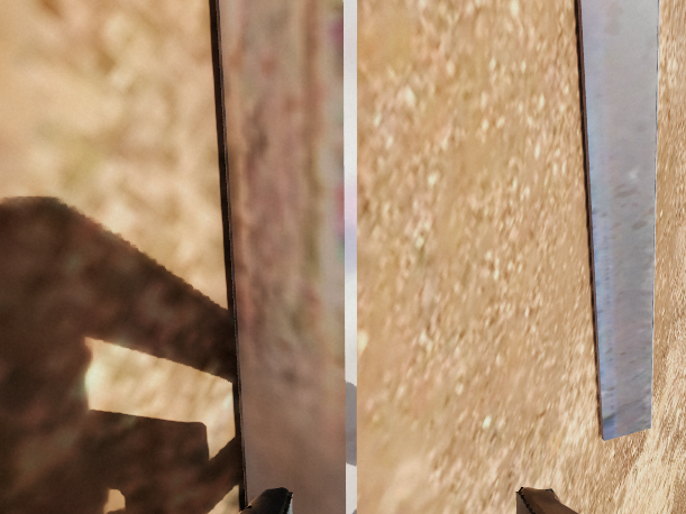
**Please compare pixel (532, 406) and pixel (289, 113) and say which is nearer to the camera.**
pixel (289, 113)

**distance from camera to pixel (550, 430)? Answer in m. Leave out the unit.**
0.22

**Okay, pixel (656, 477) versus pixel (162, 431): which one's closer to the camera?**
pixel (162, 431)

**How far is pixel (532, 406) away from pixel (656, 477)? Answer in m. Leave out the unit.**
0.29

